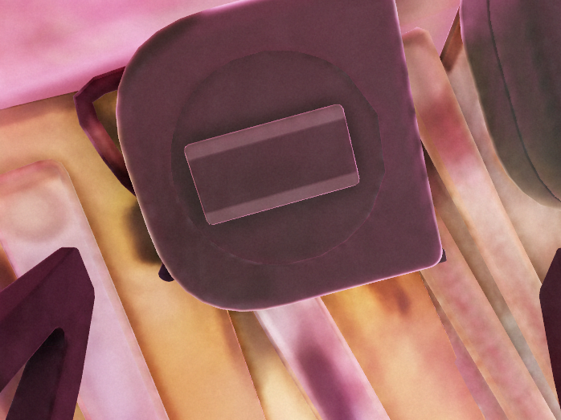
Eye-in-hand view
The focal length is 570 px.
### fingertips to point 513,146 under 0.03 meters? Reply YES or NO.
NO

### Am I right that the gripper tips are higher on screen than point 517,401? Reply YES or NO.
YES

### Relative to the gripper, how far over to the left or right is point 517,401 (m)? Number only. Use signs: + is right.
+0.065

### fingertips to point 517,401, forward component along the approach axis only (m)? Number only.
0.018

